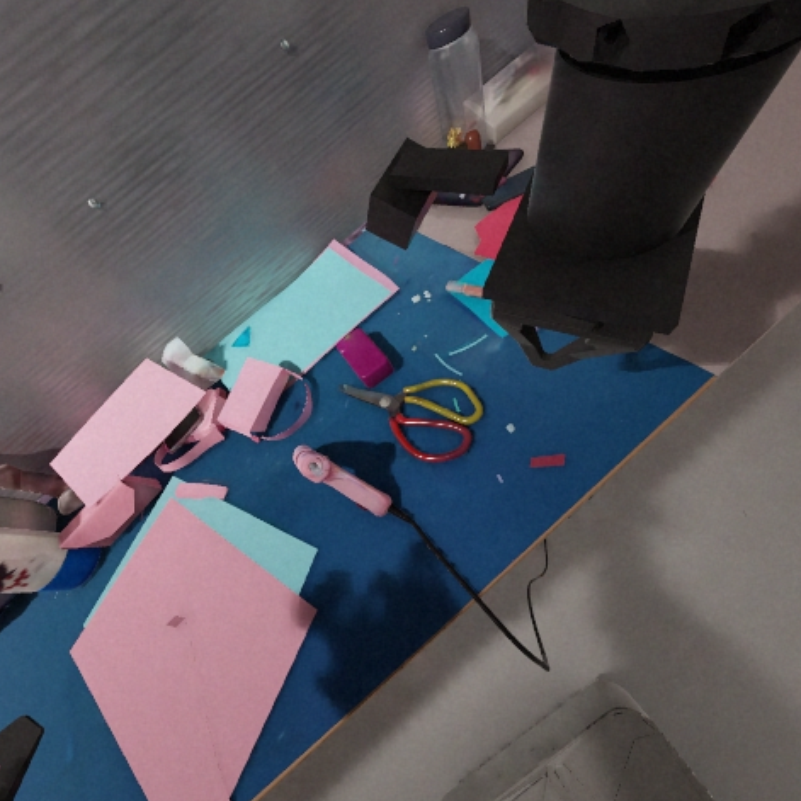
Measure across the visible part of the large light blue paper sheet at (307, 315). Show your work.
Actual size ≈ 30.7 cm
Endpoints: (226, 386), (360, 270)
Size in pixels = √((360 − 226)² + (386 − 270)²) = 177 px
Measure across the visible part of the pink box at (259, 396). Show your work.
Actual size ≈ 10.8 cm
Endpoints: (242, 433), (275, 365)
Size in pixels = √((275 − 242)² + (433 − 365)²) = 76 px
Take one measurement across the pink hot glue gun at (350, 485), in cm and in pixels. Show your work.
Actual size ≈ 14.0 cm
Endpoints: (294, 454), (411, 520)
Size in pixels = √((411 − 294)² + (520 − 454)²) = 134 px
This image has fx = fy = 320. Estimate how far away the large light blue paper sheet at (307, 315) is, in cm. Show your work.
Distance from the camera = focal length × actual size / size in pixels = 320 × 30.7 / 177 = 55.5 cm
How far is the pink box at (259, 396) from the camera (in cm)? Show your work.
Distance from the camera = focal length × actual size / size in pixels = 320 × 10.8 / 76 = 45.5 cm
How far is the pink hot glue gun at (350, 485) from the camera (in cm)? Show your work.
Distance from the camera = focal length × actual size / size in pixels = 320 × 14.0 / 134 = 33.4 cm
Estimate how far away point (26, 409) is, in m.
0.518
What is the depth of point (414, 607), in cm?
30.3
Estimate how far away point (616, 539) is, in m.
0.854
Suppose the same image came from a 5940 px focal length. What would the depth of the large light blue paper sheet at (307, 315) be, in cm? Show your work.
Distance from the camera = focal length × actual size / size in pixels = 5940 × 30.7 / 177 = 1030.3 cm
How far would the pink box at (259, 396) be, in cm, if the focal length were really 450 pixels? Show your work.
Distance from the camera = focal length × actual size / size in pixels = 450 × 10.8 / 76 = 63.9 cm
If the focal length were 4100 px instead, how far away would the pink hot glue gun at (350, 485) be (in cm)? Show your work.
Distance from the camera = focal length × actual size / size in pixels = 4100 × 14.0 / 134 = 428.4 cm
